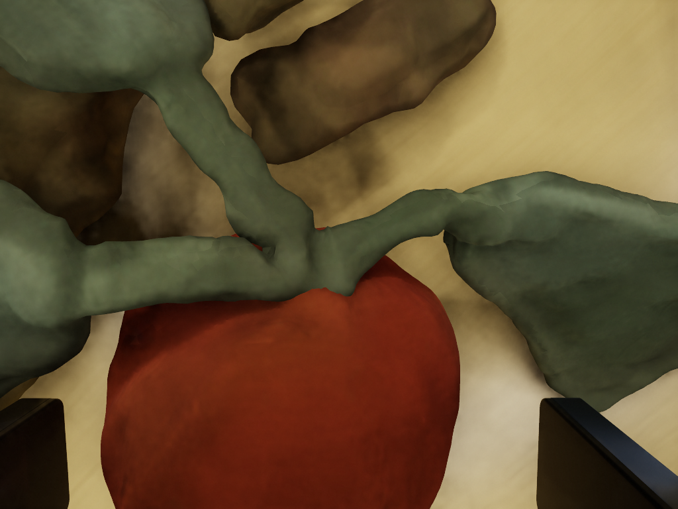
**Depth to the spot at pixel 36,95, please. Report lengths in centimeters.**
~9.3 centimeters

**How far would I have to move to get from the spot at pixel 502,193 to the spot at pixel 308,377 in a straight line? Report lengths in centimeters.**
~5.0 centimeters

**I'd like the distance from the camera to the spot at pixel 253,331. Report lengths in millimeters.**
~80 millimeters

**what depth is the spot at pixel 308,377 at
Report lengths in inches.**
~3.1 inches

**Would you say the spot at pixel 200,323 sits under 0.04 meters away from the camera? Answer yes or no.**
No

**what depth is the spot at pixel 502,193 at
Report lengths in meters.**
~0.098 meters

